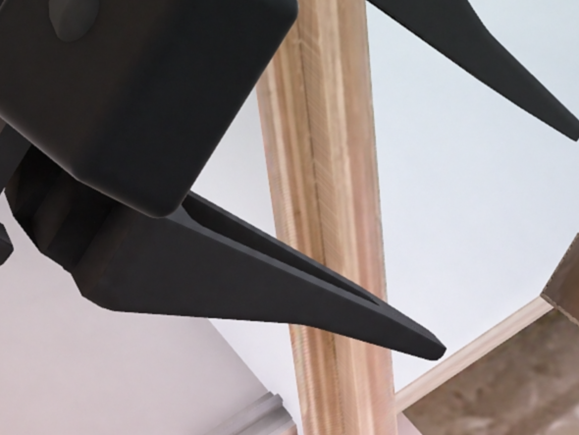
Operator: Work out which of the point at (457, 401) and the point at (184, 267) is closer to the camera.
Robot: The point at (184, 267)
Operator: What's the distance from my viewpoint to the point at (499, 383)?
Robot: 1166 mm
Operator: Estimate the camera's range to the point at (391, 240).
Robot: 1113 mm
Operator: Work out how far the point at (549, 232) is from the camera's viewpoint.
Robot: 1111 mm
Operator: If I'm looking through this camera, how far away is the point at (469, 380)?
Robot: 1167 mm
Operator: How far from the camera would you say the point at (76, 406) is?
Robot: 1085 mm
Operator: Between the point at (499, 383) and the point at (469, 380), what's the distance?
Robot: 12 mm
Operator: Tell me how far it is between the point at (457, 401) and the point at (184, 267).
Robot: 631 mm
